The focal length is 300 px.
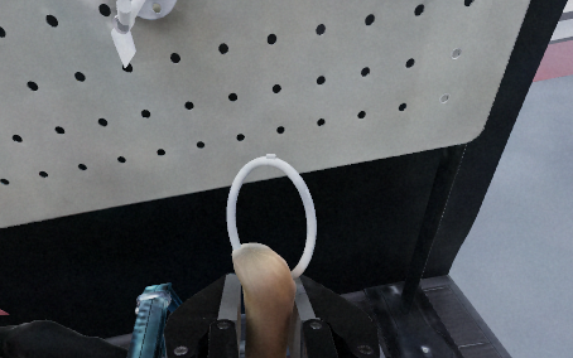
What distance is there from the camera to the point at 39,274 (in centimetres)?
30.5

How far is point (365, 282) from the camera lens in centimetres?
43.6

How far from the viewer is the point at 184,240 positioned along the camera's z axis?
325 mm

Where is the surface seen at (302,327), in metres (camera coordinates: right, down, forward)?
(0.004, 0.047, 0.090)

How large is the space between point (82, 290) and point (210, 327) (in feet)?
1.178

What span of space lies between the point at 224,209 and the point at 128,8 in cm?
25.1

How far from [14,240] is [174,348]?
330 millimetres

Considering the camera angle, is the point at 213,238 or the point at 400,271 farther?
the point at 400,271

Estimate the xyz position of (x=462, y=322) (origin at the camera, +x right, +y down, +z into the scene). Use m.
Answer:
(0.222, 0.190, 0.401)

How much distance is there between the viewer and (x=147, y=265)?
1.096 feet

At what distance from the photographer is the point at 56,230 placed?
11.06 inches

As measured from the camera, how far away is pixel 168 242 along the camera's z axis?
32.2cm

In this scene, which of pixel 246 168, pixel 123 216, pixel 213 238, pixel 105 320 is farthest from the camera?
pixel 105 320

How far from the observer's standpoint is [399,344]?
372 mm

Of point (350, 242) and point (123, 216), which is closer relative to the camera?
point (123, 216)

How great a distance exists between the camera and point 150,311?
0.485 ft

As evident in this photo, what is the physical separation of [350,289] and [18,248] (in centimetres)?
42.1

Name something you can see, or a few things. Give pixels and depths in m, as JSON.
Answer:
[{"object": "hand trowel", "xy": [266, 301], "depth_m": 0.090}]
